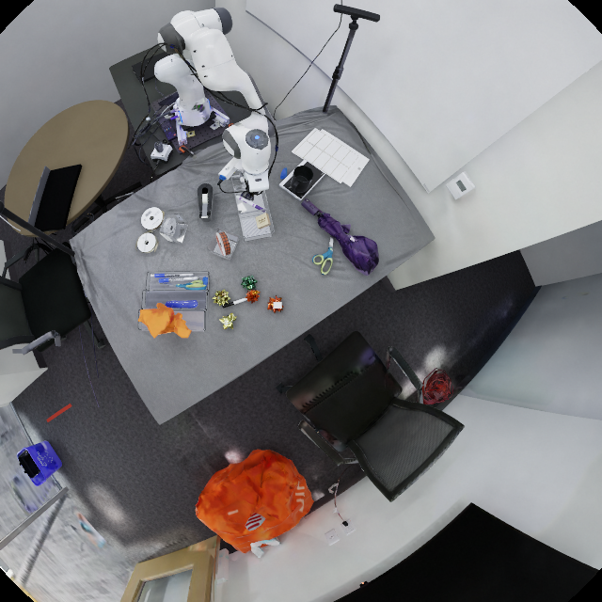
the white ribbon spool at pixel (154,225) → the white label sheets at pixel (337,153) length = 0.9 metres
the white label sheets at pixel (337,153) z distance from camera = 1.2 metres
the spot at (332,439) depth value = 1.3 metres
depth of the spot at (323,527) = 1.4 metres
